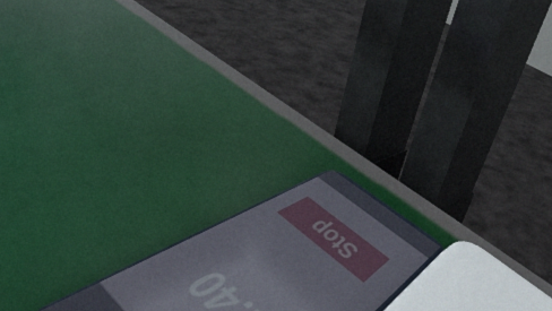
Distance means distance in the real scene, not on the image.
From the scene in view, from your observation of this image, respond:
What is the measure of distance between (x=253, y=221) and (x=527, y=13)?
359mm

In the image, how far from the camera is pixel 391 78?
59.5 cm

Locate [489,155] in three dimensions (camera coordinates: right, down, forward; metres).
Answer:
(0.686, 0.000, 1.930)

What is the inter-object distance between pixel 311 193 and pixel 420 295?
0.274ft

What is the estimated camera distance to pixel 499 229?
160.1cm

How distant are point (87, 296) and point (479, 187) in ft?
5.53

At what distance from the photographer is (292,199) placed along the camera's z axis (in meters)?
0.27

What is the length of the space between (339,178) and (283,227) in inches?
1.99

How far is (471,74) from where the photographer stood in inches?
20.34

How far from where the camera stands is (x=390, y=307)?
207 mm

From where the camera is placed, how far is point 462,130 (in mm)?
537

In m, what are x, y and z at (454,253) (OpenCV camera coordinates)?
(0.070, 0.039, 0.234)

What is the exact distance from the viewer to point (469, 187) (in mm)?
623

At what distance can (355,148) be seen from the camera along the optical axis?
643 millimetres

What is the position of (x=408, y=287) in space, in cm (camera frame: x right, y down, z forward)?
(4.8, 4.8, 21.7)

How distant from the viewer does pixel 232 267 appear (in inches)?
9.16

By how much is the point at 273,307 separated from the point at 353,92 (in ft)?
1.41
